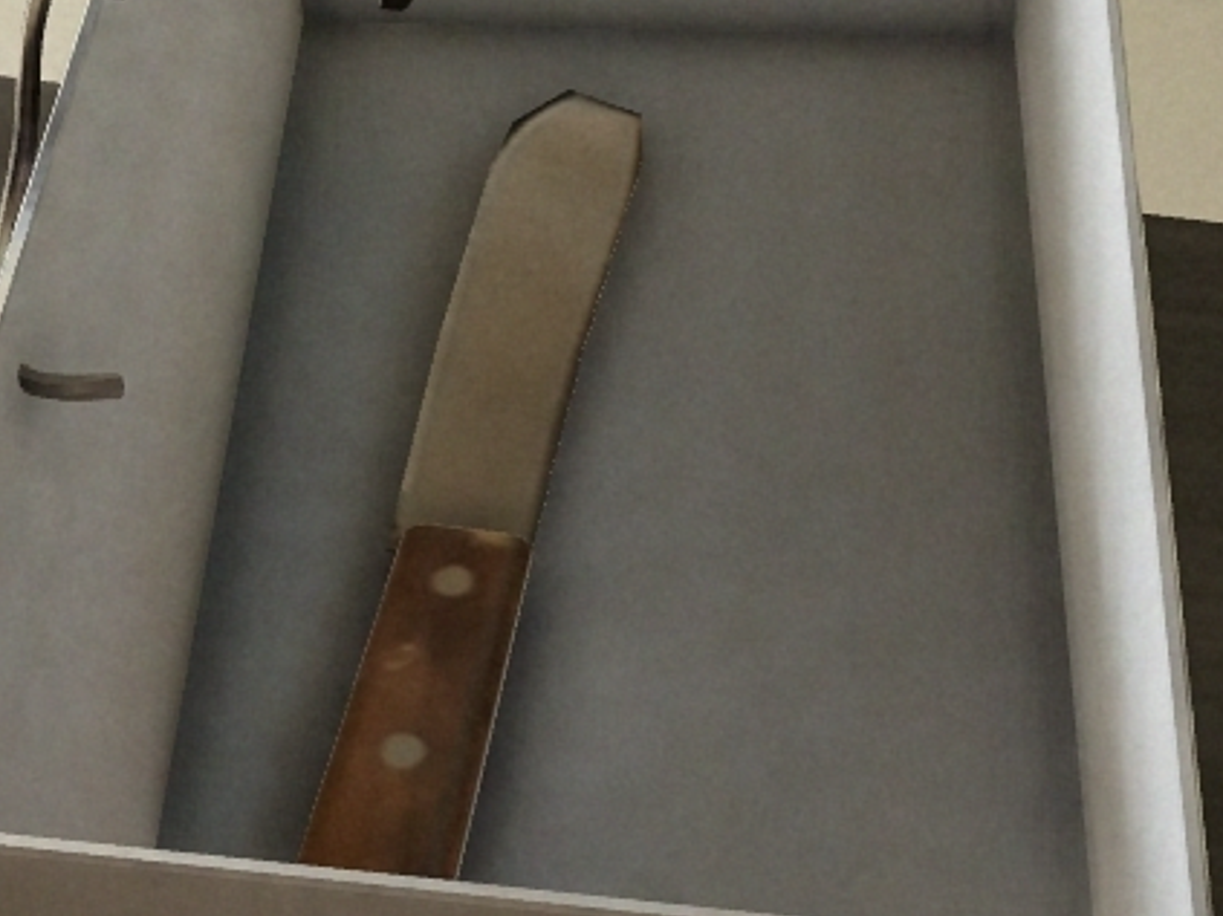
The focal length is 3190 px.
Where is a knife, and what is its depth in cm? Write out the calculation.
Position in the image: (553, 275)
Opposite edges: (404, 468), (543, 506)
Span in the image = sqrt((543 - 404)**2 + (506 - 468)**2) = 144 px
Real span ~ 2.3 cm
Depth = focal length * real span / span in the image = 3190 * 2.3 / 144 = 51.0 cm
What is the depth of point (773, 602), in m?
0.492
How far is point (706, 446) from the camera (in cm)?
52.0
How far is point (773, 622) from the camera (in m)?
0.489
